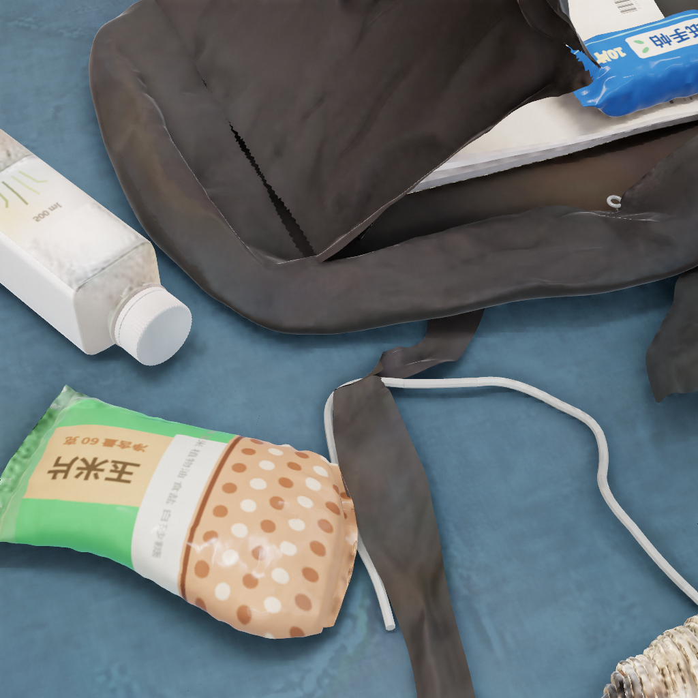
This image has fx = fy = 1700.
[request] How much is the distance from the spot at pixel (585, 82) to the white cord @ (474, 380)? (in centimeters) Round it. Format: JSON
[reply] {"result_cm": 16}
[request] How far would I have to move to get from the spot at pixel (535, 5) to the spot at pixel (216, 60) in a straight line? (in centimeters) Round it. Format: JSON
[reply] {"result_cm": 22}
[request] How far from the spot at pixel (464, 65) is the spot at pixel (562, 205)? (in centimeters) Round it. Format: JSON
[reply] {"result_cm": 10}
